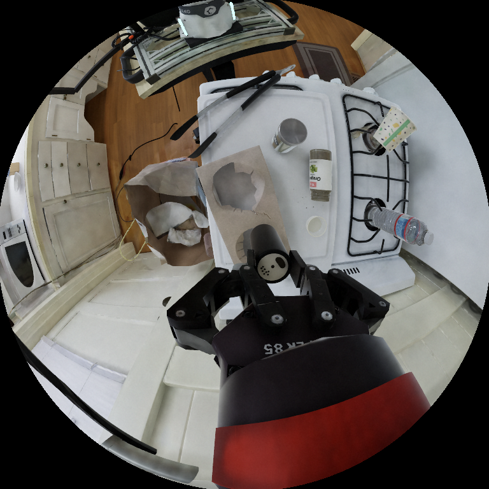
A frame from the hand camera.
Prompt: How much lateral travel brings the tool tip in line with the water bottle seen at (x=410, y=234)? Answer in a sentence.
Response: The left/right displacement of the water bottle seen at (x=410, y=234) relative to the tool tip is 33 cm to the right.

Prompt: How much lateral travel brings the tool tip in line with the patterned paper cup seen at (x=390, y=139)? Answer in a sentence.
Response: The left/right displacement of the patterned paper cup seen at (x=390, y=139) relative to the tool tip is 32 cm to the right.

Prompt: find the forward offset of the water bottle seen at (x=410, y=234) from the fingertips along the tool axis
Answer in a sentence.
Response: The approach-axis offset between the TCP and the water bottle seen at (x=410, y=234) is 8 cm.

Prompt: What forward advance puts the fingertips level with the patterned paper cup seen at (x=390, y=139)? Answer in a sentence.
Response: Counting only the direction the gripper points, the patterned paper cup seen at (x=390, y=139) is ahead of the jaw tips by 16 cm.

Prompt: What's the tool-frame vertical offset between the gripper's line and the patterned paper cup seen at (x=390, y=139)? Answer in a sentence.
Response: In the wrist camera image, the vertical offset of the patterned paper cup seen at (x=390, y=139) from the gripper's pointing line is 22 cm up.

